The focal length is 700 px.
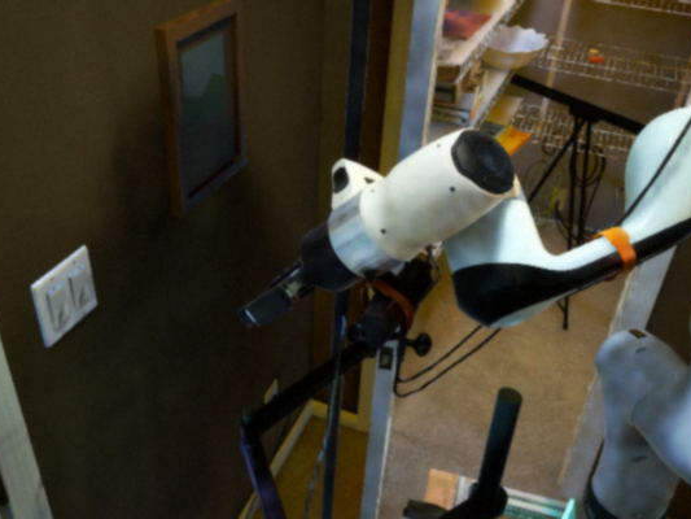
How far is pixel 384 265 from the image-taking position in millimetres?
705

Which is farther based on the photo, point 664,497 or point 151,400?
point 151,400

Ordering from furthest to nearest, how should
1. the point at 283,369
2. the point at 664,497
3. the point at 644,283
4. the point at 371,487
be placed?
the point at 283,369 > the point at 644,283 > the point at 371,487 > the point at 664,497

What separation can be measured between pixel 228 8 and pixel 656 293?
1206mm

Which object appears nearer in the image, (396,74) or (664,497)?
(664,497)

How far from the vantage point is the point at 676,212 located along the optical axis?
70.4cm

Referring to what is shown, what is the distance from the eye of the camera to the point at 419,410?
8.111ft

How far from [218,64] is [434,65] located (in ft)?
1.671

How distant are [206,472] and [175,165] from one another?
2.776 feet

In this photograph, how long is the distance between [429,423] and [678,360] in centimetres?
151.8

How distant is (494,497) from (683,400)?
27.1 cm

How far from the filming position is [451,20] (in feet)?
6.747

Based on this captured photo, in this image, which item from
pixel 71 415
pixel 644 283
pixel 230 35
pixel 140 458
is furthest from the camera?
pixel 644 283

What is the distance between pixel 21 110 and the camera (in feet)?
2.803

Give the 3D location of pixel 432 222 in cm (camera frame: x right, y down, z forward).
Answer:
(7.9, -3.4, 64.6)

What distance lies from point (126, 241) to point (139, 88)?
24.4cm

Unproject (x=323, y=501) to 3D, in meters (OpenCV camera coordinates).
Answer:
(-0.040, 0.437, 1.275)

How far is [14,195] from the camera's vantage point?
34.59 inches

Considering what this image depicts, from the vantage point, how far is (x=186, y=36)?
111.3cm

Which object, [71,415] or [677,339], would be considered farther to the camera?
[677,339]

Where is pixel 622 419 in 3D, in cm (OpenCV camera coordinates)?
(39.2, 22.6, 100.3)

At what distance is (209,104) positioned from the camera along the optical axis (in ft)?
4.121

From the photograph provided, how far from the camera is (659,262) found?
5.541 feet
